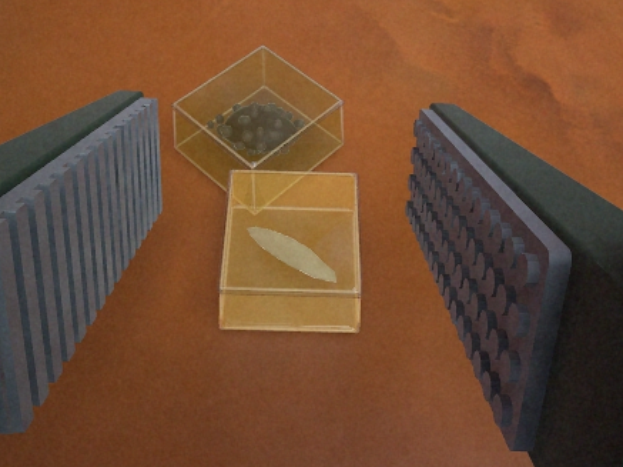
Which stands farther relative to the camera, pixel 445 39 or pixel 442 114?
pixel 445 39

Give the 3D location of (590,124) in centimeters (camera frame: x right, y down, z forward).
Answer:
(7.4, -2.9, 17.0)

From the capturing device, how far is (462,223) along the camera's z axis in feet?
0.271

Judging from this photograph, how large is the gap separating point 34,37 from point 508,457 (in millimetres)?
162

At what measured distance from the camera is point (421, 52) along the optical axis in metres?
0.183

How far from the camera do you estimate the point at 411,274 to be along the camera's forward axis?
143mm

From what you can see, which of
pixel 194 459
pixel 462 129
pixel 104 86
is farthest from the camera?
pixel 104 86

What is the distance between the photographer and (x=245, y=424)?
0.123 metres

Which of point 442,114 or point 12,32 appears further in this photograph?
point 12,32

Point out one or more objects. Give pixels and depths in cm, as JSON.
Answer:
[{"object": "transparent block", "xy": [290, 254], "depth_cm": 12.5}]

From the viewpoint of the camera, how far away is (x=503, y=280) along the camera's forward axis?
67 millimetres

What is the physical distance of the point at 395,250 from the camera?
0.479 ft

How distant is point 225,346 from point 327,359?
21 mm

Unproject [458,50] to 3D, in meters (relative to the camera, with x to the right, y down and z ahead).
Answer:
(0.042, -0.052, 0.184)

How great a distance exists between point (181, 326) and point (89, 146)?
0.197 ft

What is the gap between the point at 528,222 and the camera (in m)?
0.062

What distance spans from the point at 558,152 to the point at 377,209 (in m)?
0.051

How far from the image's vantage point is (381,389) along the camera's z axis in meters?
0.128
